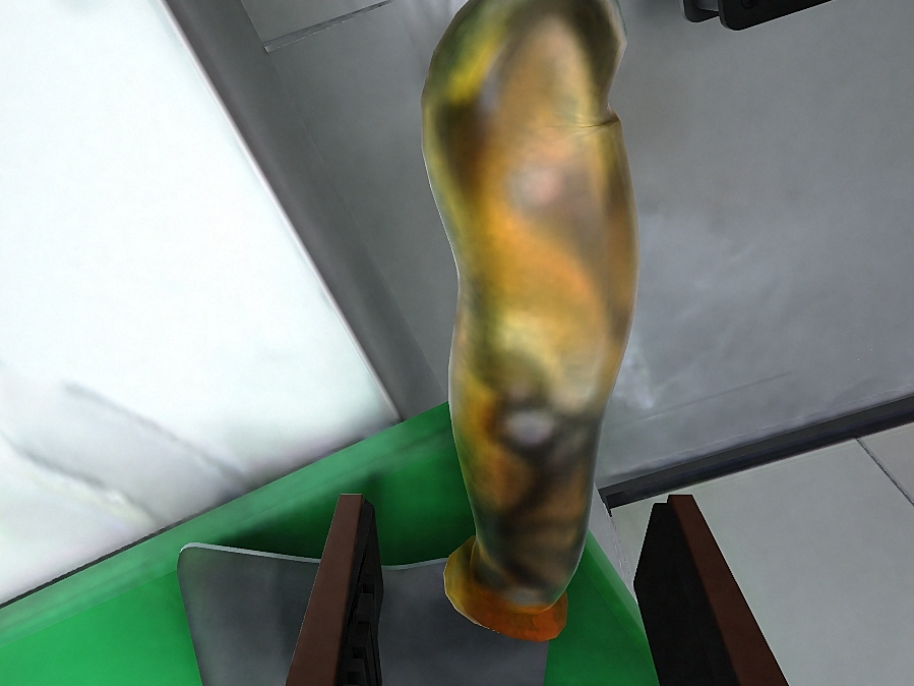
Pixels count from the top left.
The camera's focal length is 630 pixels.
Should you shift left or right to be lined up with the spot at [144, 591]?
Answer: left
How far would my fingertips travel in a straight line to get to the spot at [187, 661]? Roughly is fine. Don't use digits.
Answer: ten centimetres
How far away from the fingertips is the spot at [282, 544]? Roughly is fine. Don't use digits.
Answer: six centimetres
From this vantage point, how far off is the spot at [144, 591]? Roughly is fine. Don't use digits.
Answer: fifteen centimetres
